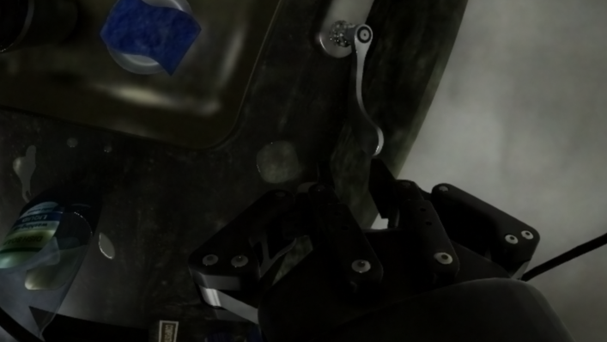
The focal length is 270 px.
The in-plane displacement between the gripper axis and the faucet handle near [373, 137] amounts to 0.029 metres to the right and 0.007 metres up.
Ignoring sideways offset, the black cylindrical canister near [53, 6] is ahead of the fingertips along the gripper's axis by 0.078 metres.
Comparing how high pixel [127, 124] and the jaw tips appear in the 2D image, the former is higher.
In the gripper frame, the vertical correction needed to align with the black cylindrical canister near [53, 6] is 0.165 metres up.
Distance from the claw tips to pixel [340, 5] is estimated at 0.176 metres.
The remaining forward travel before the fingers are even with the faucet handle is 0.056 metres.
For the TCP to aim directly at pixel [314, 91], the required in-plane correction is 0.016 metres to the left and 0.033 metres up.
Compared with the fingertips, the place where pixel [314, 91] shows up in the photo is higher.
